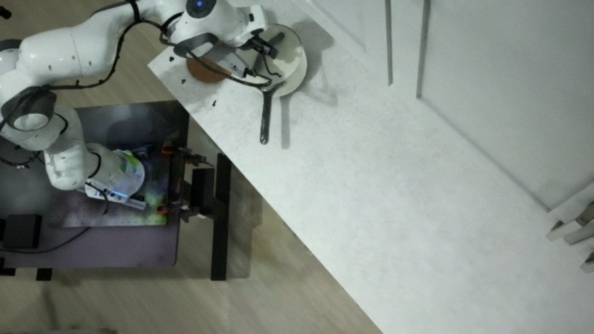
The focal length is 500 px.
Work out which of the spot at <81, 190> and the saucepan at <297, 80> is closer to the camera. the saucepan at <297, 80>
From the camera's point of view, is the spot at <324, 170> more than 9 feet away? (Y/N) N
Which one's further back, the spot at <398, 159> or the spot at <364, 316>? the spot at <364, 316>
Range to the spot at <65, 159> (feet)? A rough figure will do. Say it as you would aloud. four feet
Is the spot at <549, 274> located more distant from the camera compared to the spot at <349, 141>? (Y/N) N
